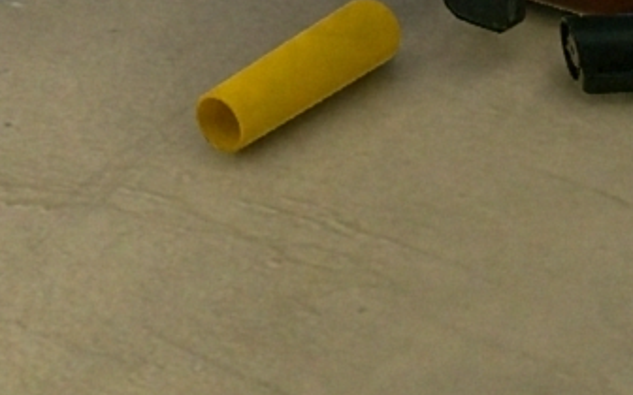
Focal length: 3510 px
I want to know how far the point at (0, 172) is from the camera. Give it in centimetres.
58.7 cm

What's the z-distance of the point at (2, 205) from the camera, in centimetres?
57.7 cm

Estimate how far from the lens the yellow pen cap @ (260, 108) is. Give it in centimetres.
58.5 cm

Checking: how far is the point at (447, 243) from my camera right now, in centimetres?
55.9 cm

